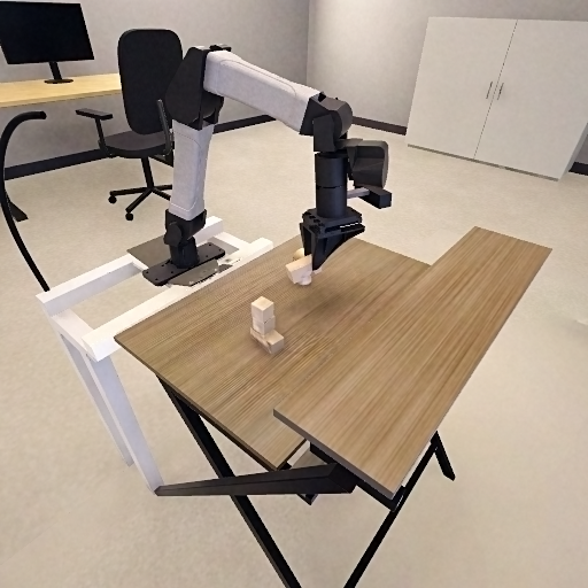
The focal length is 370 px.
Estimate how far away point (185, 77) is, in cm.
59.5
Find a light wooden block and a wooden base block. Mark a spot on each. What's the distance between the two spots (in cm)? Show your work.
Light wooden block: pixel (261, 311), depth ≈ 63.6 cm
Wooden base block: pixel (272, 341), depth ≈ 65.5 cm
Gap in the image plane ≈ 5.7 cm
Depth gap = 65.5 − 63.6 = 1.9 cm
Straight-line distance = √(gap in the image plane² + depth gap²) = √(5.7² + 1.9²) = 6.0 cm
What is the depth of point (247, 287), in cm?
82.0
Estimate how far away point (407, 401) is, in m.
0.434
